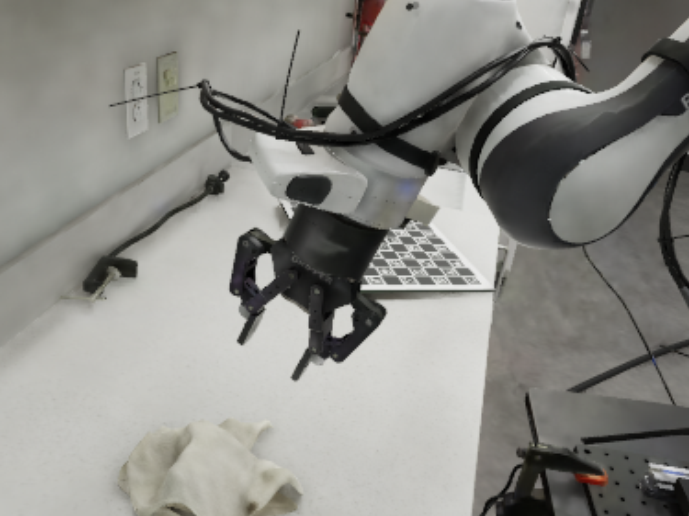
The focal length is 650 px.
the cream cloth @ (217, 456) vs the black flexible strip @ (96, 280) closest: the cream cloth
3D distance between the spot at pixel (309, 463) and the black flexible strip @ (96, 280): 46.0 cm
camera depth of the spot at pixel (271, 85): 171.9 cm
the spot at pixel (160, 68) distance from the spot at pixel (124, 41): 12.2 cm
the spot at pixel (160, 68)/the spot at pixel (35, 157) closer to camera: the spot at pixel (35, 157)
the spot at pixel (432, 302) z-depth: 107.1 cm
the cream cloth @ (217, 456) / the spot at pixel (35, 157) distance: 47.4 cm
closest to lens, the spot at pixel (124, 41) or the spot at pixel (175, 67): the spot at pixel (124, 41)
